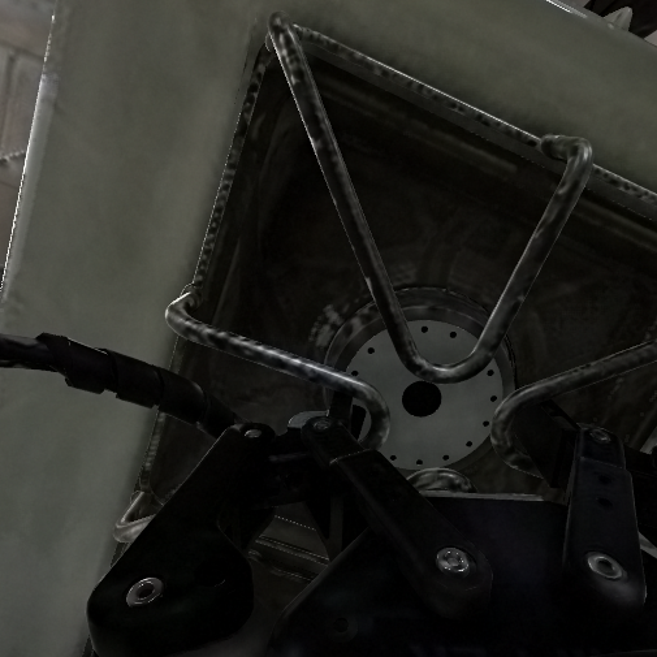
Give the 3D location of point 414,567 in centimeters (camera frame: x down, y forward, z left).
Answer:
(4.0, 6.5, -1.5)

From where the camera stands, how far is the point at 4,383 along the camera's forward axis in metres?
0.182

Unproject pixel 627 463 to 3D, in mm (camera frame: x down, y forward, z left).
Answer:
(38, 104, -85)

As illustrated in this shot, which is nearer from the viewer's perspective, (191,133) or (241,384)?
(191,133)

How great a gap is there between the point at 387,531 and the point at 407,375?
10.7 cm

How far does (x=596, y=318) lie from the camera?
18.7 cm

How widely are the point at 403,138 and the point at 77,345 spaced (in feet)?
0.440

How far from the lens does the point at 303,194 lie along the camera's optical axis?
0.185 m

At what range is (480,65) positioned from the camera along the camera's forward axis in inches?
5.40

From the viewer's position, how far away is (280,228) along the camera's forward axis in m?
0.190

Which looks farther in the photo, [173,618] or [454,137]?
[454,137]

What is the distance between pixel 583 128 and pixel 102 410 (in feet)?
0.765

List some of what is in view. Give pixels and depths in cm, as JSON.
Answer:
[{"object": "grate", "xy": [565, 201], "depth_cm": 11.5}]

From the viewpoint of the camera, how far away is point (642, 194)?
0.458 ft

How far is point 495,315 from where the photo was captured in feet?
0.420

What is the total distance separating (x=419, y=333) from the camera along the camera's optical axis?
170mm

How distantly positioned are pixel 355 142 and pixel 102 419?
17.1 centimetres

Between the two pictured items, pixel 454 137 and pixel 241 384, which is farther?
pixel 241 384
